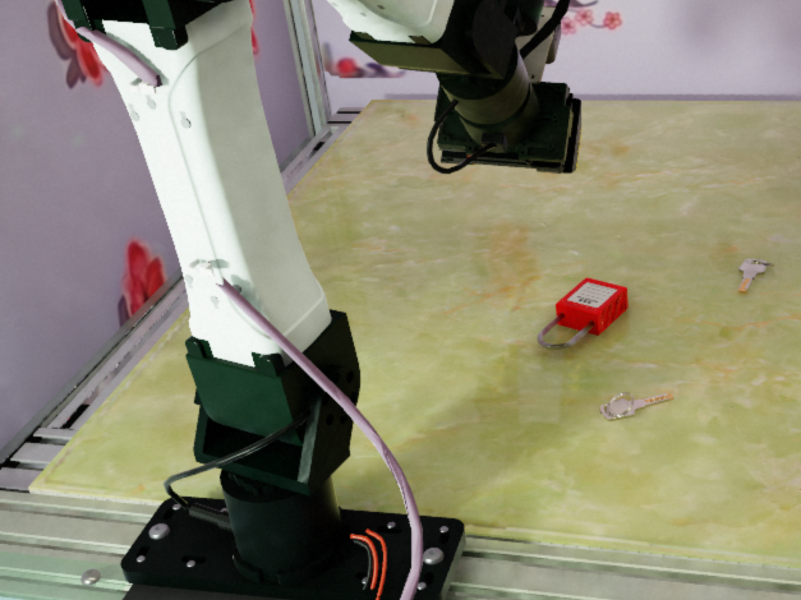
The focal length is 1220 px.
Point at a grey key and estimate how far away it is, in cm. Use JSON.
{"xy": [630, 409], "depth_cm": 82.8}
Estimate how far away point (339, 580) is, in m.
0.698
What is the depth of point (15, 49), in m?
0.968
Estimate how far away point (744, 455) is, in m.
0.788
